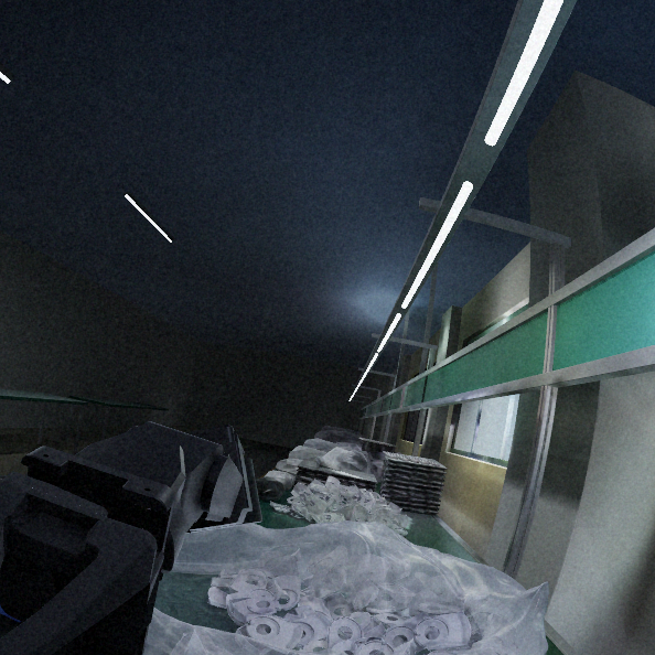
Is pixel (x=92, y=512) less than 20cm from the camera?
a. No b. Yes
b
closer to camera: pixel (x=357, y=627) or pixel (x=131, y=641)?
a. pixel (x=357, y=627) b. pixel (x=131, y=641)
b
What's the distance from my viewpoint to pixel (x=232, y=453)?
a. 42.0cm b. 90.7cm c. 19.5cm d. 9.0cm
a
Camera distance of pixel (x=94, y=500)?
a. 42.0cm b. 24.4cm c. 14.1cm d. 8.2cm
c
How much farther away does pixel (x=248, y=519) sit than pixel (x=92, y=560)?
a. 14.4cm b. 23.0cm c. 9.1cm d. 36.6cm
d
